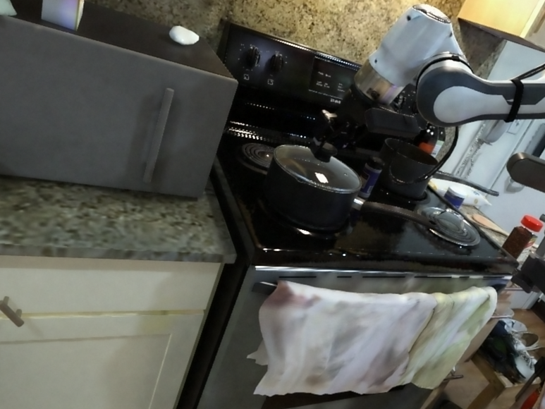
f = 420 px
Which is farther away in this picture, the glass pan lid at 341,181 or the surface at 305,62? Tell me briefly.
The surface at 305,62 is further.
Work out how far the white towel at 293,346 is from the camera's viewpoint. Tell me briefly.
Maybe 33.7 in.
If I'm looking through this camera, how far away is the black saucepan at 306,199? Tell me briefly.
The black saucepan at 306,199 sits about 33.1 in away.
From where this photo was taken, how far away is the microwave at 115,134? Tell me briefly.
The depth is 32.5 in.
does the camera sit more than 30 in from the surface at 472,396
Yes
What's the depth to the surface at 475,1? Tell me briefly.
About 50.3 in from the camera.
